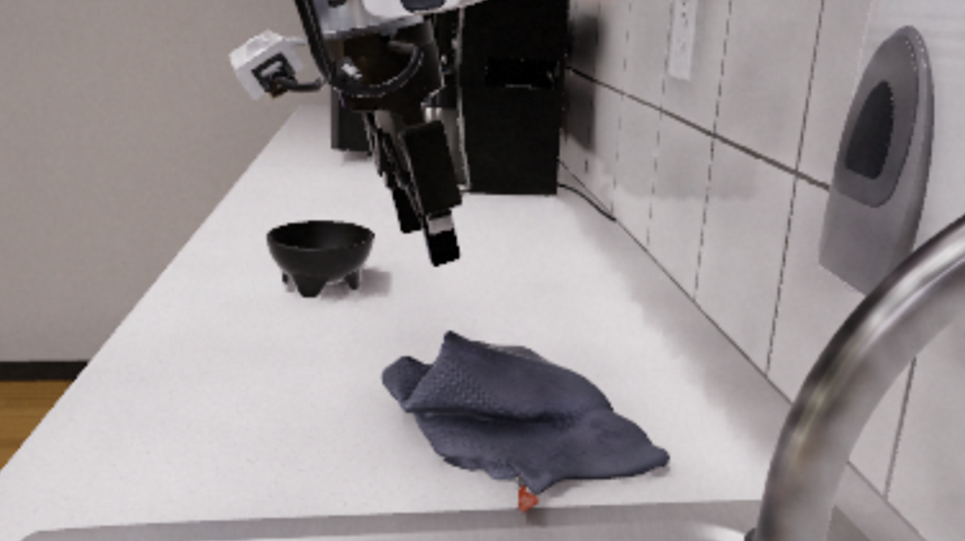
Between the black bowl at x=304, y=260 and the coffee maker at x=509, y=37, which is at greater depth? The coffee maker.
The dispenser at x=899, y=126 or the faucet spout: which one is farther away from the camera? The dispenser.
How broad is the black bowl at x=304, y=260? Approximately 10.5 cm.
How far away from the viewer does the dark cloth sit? Approximately 64.3 cm.
